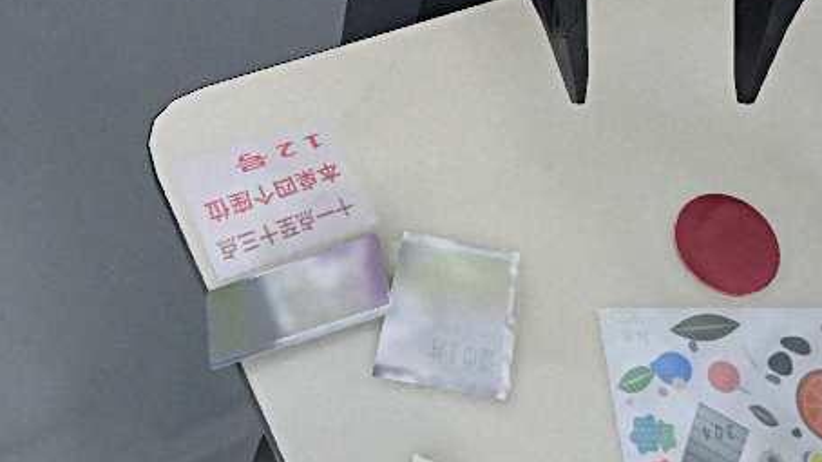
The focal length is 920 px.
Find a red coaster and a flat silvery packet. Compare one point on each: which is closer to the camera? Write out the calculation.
Red coaster: at (721, 256), depth ≈ 73.8 cm
Flat silvery packet: at (448, 332), depth ≈ 66.9 cm
Comparison: 66.9 < 73.8
Closer to the camera: flat silvery packet
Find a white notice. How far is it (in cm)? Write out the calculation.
Pixel: (236, 185)
Edges: (195, 223), (349, 165)
Apparent size = sqrt((349 - 195)^2 + (223 - 165)^2) = 165 px
Real size ≈ 12.7 cm
Depth = focal length * real size / apparent size = 920 * 12.7 / 165 = 70.8 cm
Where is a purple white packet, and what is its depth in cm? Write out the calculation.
Pixel: (248, 332)
Edges: (208, 331), (385, 272)
Apparent size = sqrt((385 - 208)^2 + (331 - 272)^2) = 187 px
Real size ≈ 13.2 cm
Depth = focal length * real size / apparent size = 920 * 13.2 / 187 = 64.9 cm
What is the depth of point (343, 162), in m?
0.730
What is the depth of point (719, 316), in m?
0.715
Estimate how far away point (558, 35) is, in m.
0.449
